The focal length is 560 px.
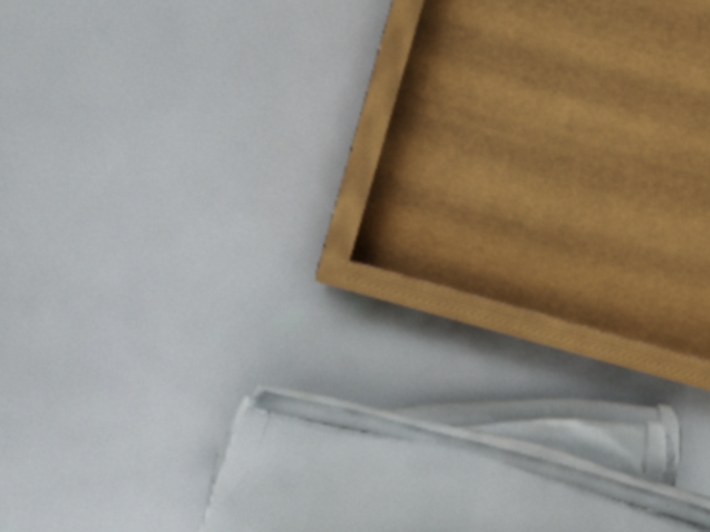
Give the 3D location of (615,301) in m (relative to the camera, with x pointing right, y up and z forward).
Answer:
(0.083, -0.012, 0.186)

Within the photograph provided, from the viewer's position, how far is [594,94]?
181 mm

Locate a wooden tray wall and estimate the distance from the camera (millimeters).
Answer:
(387, 69), 160 millimeters

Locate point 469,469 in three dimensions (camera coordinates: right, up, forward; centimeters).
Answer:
(3.1, -5.5, 15.1)

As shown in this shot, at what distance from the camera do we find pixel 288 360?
188 millimetres

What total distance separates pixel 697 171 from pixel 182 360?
0.17 metres

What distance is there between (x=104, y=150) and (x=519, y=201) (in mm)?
134

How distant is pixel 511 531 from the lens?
6.02 inches

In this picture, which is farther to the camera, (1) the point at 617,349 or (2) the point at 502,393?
(2) the point at 502,393

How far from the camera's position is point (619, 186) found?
18.3 centimetres

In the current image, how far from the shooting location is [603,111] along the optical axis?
0.18m

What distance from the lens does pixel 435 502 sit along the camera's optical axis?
0.15m

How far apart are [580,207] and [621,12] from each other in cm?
5.8

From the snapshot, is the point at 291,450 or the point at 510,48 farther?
the point at 510,48

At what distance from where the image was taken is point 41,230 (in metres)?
0.18

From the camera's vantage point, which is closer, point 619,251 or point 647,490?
point 647,490

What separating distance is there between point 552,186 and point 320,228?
74 millimetres

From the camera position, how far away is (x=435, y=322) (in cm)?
19.1
